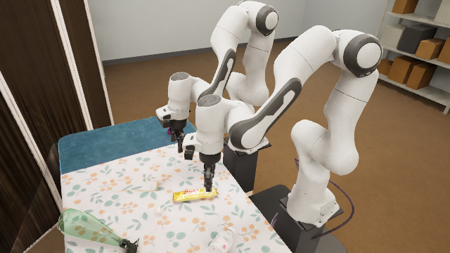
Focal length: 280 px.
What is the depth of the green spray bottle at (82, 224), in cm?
96.5
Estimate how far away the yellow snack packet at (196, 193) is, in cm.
118.4
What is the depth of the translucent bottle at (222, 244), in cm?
91.8
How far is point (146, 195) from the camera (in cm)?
117.3
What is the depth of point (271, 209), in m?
1.82
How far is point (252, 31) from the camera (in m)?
1.19
